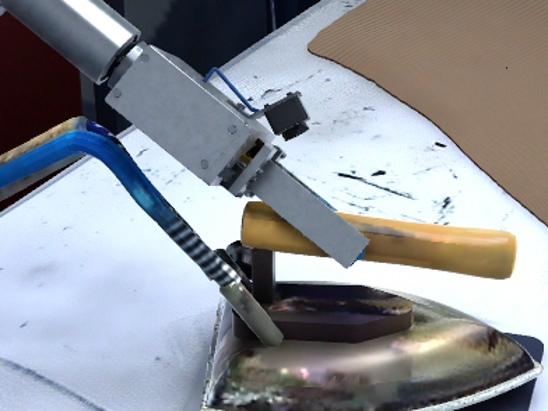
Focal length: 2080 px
camera depth of the iron at pixel (315, 347)	1.3 meters.
camera range to pixel (55, 146)	1.3 meters.
pixel (274, 351) ↔ pixel (55, 146) distance	0.2 meters.
Distance (pixel (222, 404), pixel (264, 259))	0.1 meters.
spatial distance pixel (122, 48) to the iron at pixel (315, 347)	0.2 meters.
measured depth of pixel (122, 48)	1.3 meters.
camera range to pixel (274, 351)	1.3 meters.
pixel (264, 259) depth value	1.3 meters.
